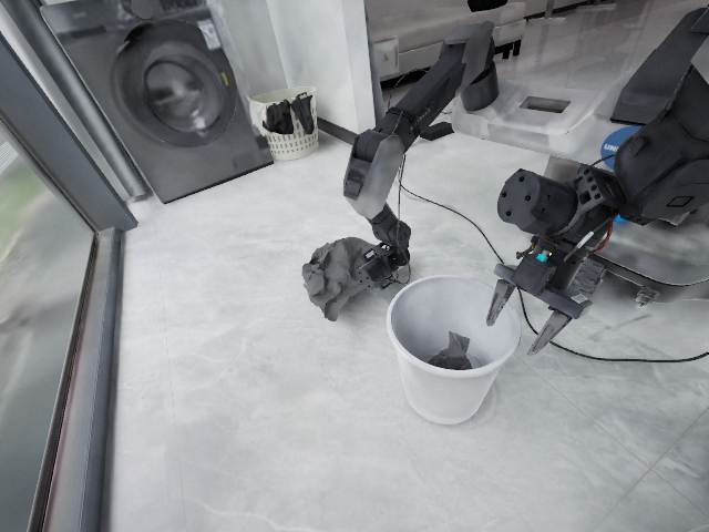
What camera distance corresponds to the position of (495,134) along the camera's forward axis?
0.695 metres

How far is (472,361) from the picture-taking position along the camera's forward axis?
2.125 feet

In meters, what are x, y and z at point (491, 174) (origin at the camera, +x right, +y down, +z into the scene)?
(0.625, -0.418, 1.428)

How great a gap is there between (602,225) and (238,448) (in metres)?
0.756

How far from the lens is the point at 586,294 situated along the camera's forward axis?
29.80 inches

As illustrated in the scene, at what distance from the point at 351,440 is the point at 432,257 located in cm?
62.2

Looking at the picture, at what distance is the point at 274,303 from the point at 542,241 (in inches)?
31.42

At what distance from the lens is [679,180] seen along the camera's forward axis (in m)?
0.263

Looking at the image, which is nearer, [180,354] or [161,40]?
[180,354]

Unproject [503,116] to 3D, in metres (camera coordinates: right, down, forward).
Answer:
(0.326, -0.326, 0.683)

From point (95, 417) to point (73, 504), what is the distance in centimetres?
19.0

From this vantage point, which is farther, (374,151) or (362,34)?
(362,34)

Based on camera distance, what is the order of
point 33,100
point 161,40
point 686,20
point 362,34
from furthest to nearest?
point 362,34, point 161,40, point 33,100, point 686,20

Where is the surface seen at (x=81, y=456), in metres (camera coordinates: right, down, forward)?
(-0.587, 0.408, 0.671)

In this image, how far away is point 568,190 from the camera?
329 mm

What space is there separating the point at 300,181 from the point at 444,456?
4.642 feet

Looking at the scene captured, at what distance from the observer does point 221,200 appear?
1.627m

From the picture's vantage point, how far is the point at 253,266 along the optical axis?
1156 millimetres

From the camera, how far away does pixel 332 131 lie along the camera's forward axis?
2.037 meters

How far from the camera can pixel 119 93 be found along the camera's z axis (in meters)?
1.365

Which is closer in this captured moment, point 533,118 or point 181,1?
point 533,118

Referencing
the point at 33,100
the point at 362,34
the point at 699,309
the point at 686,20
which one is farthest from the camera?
the point at 362,34

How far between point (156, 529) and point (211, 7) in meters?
1.843
